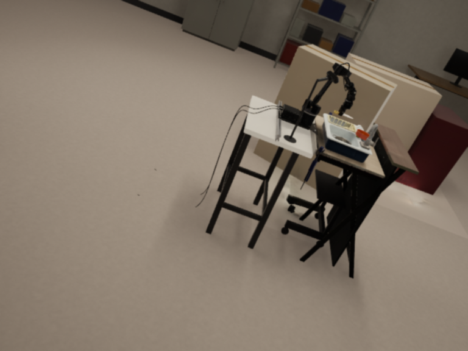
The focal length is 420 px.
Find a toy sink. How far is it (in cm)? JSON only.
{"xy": [356, 154], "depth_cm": 232.2}
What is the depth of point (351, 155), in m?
2.319
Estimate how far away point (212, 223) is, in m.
2.548
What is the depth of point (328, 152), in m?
2.319
